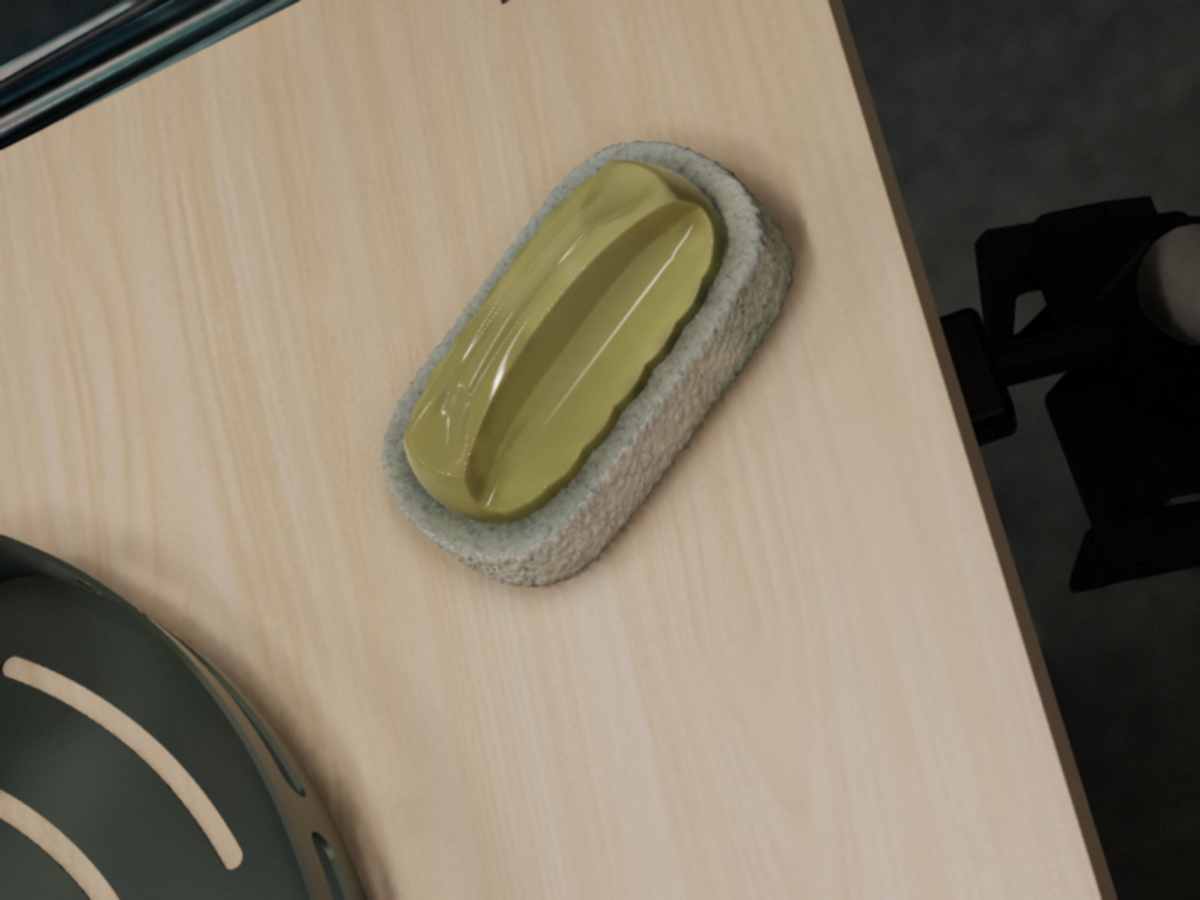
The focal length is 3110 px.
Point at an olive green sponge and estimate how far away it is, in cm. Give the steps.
Pixel: (559, 329)
Edges: (447, 551), (727, 168)
Size in pixels = √((727 - 447)² + (551 - 168)²) = 474 px
Actual size ≈ 13.5 cm
Depth = focal length · actual size / size in pixels = 3110 · 13.5 / 474 = 88.6 cm
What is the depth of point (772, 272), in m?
0.876
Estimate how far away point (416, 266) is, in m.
0.951
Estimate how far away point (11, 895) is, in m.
0.925
